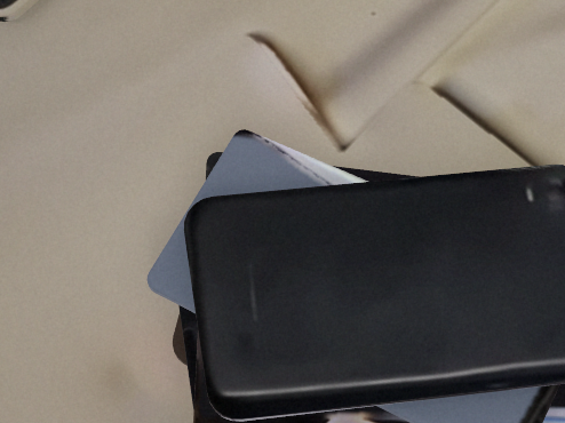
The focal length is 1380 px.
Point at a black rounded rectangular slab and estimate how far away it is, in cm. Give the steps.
Position in the image: (411, 284)
Edges: (391, 179), (416, 401)
Span in pixels = sqrt((416 - 391)**2 + (401 - 179)**2) = 223 px
Actual span ~ 7.2 cm
Distance from the camera = focal length * actual span / span in pixels = 1380 * 7.2 / 223 = 44.6 cm
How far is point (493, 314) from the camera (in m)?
0.437
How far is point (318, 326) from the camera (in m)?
0.431
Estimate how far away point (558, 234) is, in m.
0.447
